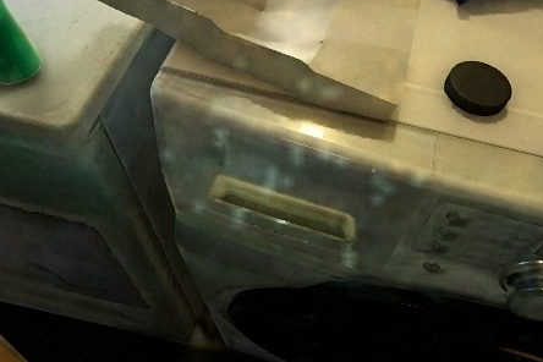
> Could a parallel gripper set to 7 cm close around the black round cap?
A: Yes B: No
A
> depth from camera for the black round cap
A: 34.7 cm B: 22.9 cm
A
